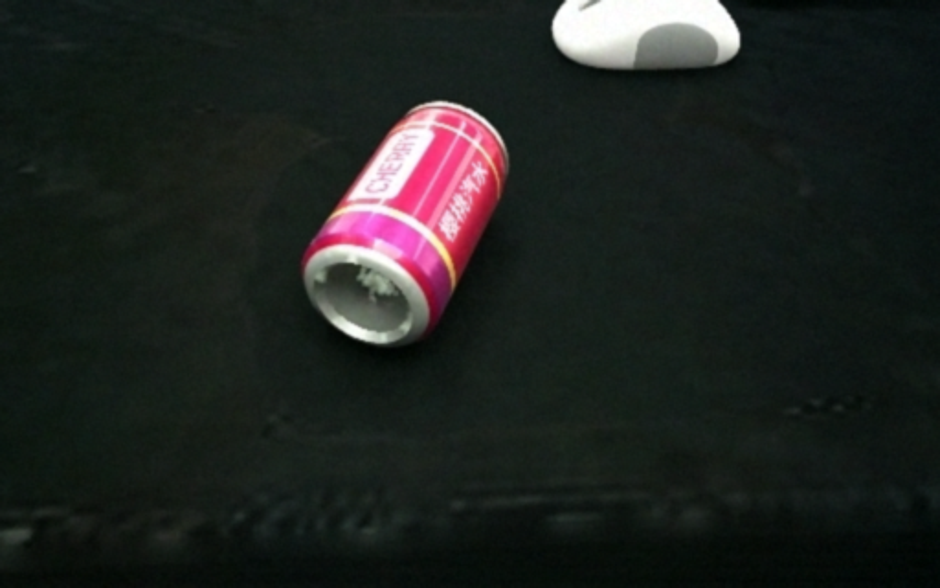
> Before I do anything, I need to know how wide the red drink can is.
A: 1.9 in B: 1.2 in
A
